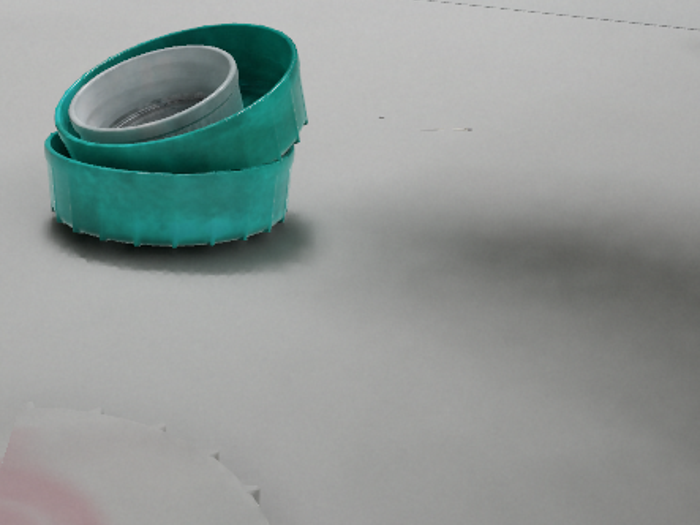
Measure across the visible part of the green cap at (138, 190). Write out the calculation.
Real size ≈ 3.8 cm
Opposite edges: (49, 186), (288, 199)
Size in the image = sqrt((288 - 49)^2 + (199 - 186)^2) = 239 px
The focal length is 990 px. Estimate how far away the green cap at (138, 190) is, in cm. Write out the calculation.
Distance = focal length * real size / size in the image = 990 * 3.8 / 239 = 15.7 cm
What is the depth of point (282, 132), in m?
0.152
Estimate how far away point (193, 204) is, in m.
0.146
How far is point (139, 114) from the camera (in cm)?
17.2
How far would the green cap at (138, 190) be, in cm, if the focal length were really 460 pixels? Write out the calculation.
Distance = focal length * real size / size in the image = 460 * 3.8 / 239 = 7.3 cm
